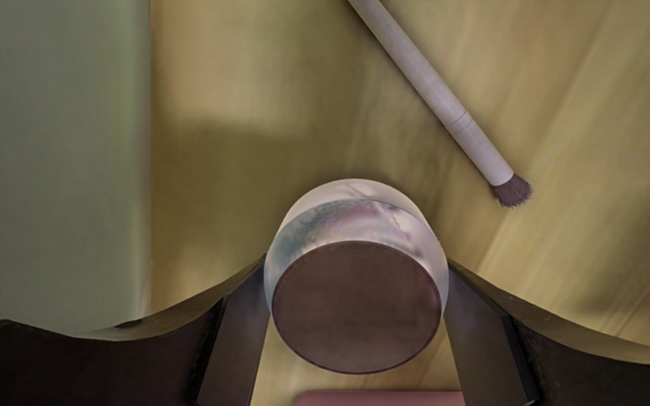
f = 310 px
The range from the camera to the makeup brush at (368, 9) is 12.1 centimeters.
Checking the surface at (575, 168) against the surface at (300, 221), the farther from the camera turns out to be the surface at (575, 168).
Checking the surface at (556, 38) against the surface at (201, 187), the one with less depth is the surface at (556, 38).
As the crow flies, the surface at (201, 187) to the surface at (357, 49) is 10.3 centimeters.
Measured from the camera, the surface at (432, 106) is 13.4 centimeters away.
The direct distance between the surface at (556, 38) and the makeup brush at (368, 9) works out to 8.1 centimeters.
